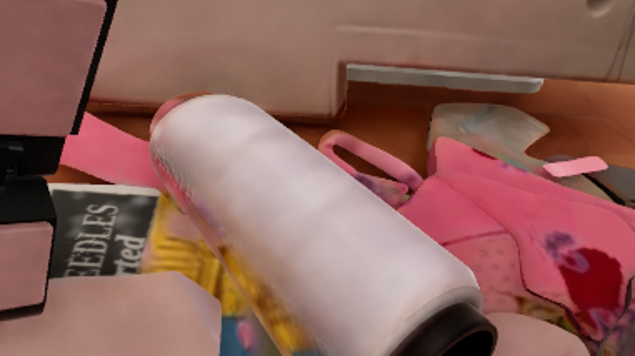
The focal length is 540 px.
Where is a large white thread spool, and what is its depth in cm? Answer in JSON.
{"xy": [344, 298], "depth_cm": 10.9}
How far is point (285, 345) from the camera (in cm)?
11.4
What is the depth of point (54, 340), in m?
0.128
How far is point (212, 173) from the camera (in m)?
0.139
